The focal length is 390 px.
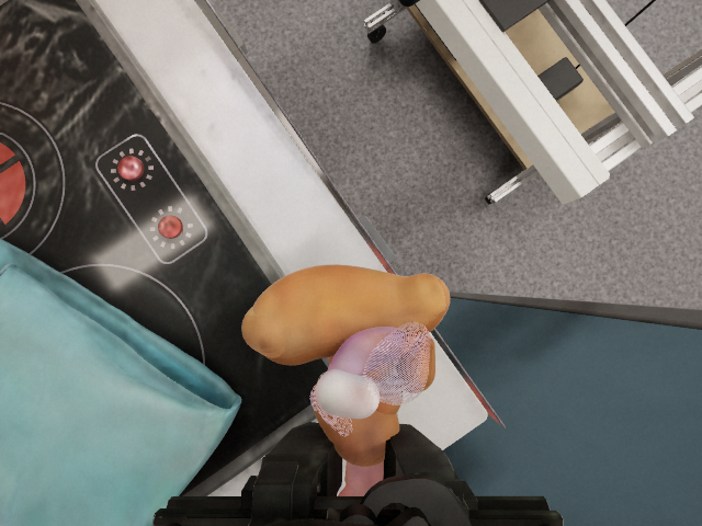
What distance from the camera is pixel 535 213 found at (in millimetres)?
855

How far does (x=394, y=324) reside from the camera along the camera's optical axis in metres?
0.118

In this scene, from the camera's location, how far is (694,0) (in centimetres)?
88.5

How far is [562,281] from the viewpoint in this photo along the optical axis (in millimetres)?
847

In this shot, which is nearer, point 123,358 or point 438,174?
point 123,358

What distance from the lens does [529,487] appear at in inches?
7.63

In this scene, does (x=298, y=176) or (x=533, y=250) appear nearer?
(x=298, y=176)

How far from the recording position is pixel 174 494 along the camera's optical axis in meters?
0.179

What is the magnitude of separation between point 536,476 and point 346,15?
956 mm

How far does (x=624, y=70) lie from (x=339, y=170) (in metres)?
0.665

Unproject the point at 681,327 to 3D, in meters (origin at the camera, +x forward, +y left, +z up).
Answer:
(0.231, -0.197, -0.038)

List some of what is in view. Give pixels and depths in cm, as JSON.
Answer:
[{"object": "orange stuffed toy", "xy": [364, 327], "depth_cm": 11.7}]

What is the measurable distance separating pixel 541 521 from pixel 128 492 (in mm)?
175

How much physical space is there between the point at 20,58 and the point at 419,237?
28.49 inches

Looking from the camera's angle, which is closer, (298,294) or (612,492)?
(298,294)

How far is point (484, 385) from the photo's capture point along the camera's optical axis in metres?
0.325

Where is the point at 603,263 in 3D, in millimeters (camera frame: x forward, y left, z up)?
(850, -553, -1)

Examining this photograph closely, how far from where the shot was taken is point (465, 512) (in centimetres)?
8.6
